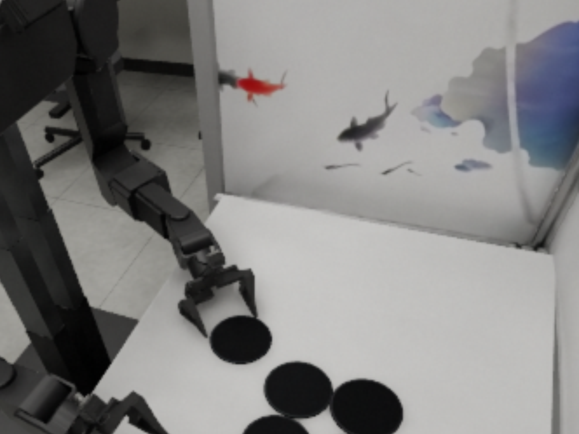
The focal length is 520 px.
| point (x=152, y=370) distance from viewpoint | 858 mm |
| point (x=267, y=345) observed depth | 907 mm |
| range to the black coaster at (x=229, y=332) | 929 mm |
